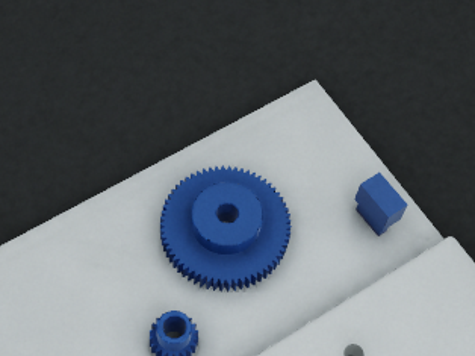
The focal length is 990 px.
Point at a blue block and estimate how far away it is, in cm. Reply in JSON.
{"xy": [389, 208], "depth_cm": 46.3}
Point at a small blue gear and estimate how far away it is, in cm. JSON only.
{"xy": [185, 349], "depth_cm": 44.3}
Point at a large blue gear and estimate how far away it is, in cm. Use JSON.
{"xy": [208, 212], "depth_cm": 46.4}
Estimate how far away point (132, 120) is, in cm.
51.6
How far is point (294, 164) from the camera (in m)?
0.50
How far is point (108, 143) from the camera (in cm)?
50.9
